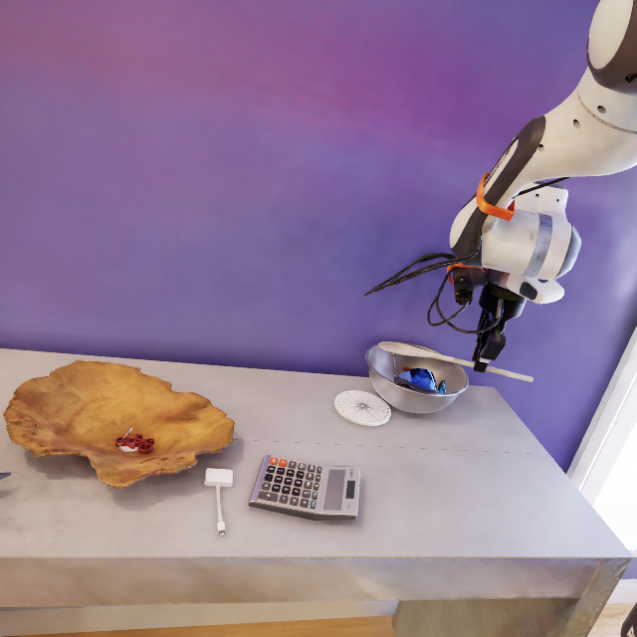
Query: Ranking the white round coaster @ (365, 413) and the wooden bowl @ (59, 406) by distance from the camera, which comes out farther?
Result: The white round coaster
Query: What's the depth of the grey calculator @ (285, 487) in this frame? A rough figure will do. Say it as you would aloud.
Result: Seventy-four centimetres
Query: Guess how far the white cable adapter @ (227, 480) is from the lens. A rough figure will do. Say it as you would aloud.
Result: Seventy-four centimetres
Query: What's the camera's distance to the red bicycle keychain @ (129, 446)? A rough figure will do. Say it as you would aloud.
Result: Seventy-six centimetres
Query: Report the depth value at the wooden spoon @ (405, 348). A rough figure will do. Say it as you would aloud.
Result: One hundred six centimetres
Query: distance from camera to point (461, 132)? A rough figure will do. Say it as you would aloud.
Result: Ninety-three centimetres
Query: From the camera's point of view, is point (419, 329) or point (247, 408) farther away?
Result: Point (419, 329)
